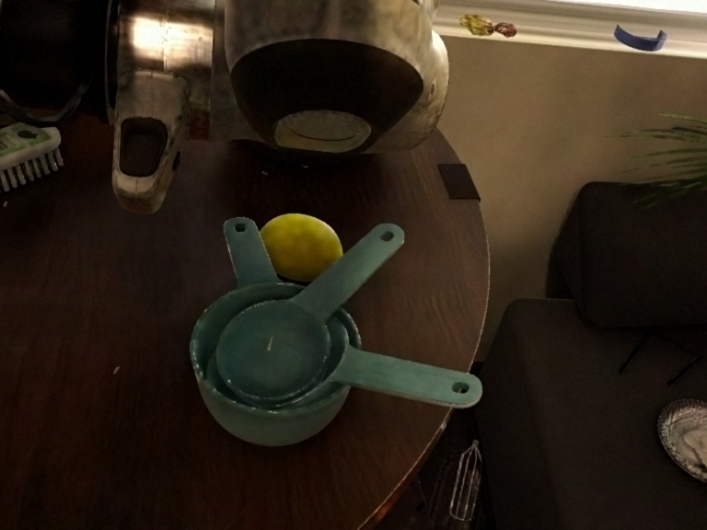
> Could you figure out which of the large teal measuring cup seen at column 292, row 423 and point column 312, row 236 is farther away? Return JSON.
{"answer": "point column 312, row 236"}
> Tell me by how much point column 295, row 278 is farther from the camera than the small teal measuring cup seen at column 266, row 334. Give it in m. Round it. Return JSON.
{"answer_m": 0.07}
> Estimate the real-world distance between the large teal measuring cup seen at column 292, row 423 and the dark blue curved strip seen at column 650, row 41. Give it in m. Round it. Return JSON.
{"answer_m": 1.27}
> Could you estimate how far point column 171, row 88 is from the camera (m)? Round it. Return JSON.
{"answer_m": 0.35}
